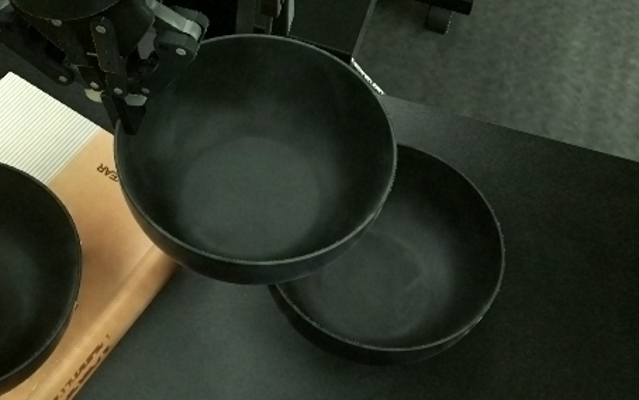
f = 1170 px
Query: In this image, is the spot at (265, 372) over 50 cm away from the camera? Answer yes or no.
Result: yes
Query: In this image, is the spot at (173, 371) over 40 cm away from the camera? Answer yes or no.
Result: yes
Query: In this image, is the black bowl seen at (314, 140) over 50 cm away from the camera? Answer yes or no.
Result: yes
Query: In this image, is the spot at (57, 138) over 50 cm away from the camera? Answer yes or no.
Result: yes
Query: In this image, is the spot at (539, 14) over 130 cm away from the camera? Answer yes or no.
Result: yes
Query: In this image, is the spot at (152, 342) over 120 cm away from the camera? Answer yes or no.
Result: no
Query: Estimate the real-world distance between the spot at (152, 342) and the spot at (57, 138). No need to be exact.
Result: 17 cm
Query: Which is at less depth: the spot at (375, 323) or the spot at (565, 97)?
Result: the spot at (375, 323)
